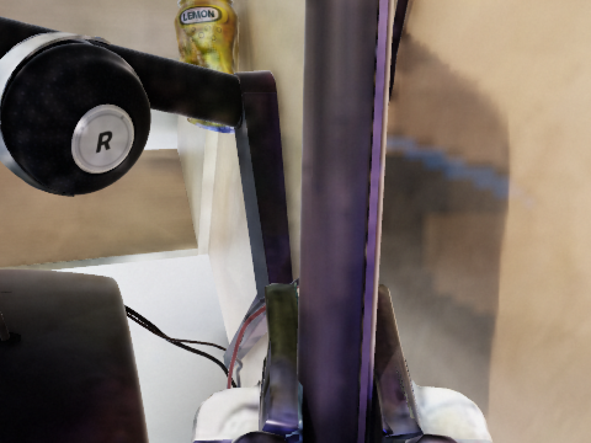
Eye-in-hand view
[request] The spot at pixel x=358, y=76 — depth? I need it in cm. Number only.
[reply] 8
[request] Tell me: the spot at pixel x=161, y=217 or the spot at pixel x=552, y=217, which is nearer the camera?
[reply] spot at pixel x=552, y=217
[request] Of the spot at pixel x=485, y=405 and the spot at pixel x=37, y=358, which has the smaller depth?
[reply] spot at pixel x=485, y=405
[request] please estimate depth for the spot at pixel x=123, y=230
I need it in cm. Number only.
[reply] 79
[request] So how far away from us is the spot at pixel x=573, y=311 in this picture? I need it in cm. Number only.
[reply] 16
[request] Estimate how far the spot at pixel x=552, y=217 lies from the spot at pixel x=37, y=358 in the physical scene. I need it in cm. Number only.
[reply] 34
